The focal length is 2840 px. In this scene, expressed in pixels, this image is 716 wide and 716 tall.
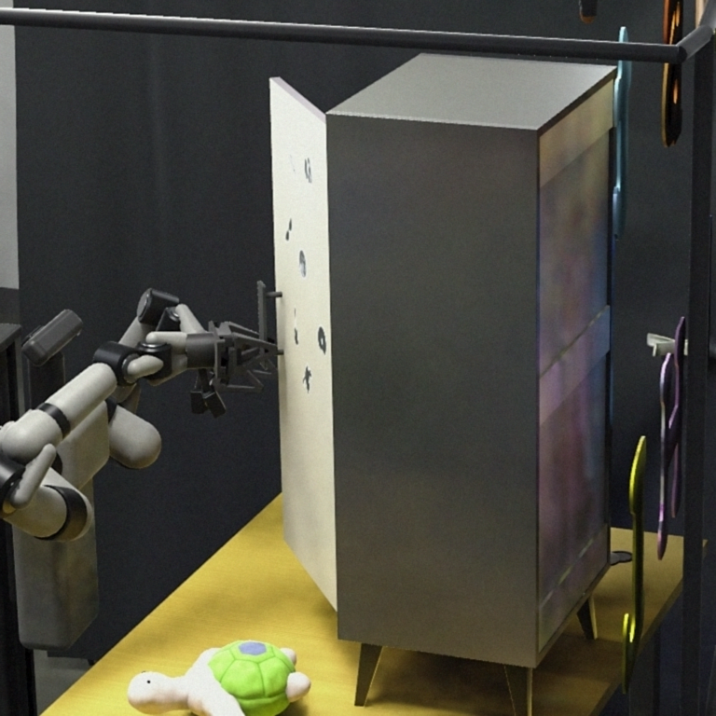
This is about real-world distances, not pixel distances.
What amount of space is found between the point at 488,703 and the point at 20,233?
76.99 inches

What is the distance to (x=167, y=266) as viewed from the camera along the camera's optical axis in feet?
19.345

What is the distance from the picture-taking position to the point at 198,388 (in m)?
4.899

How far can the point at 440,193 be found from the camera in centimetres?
405.1

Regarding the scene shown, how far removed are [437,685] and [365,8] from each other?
1.555 meters

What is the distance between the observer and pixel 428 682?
446.9 centimetres

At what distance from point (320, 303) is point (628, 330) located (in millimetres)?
1262

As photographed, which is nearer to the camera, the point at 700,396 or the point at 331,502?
the point at 700,396

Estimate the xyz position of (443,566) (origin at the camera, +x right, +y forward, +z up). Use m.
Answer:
(0.128, 4.241, -0.312)

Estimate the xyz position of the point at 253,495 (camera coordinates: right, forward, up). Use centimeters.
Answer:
(-22.0, 596.0, -28.9)

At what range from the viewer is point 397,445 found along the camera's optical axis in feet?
13.795

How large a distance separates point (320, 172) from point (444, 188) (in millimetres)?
244

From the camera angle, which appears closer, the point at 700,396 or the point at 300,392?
the point at 700,396

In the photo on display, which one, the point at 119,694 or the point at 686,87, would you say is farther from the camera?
the point at 686,87

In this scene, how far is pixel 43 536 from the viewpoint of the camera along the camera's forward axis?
4.465 m

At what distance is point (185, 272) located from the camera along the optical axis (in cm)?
585.1

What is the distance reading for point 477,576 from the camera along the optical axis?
422.6cm

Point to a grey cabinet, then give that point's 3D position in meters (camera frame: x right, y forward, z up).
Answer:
(502, 511), at (0.212, 4.177, -0.226)
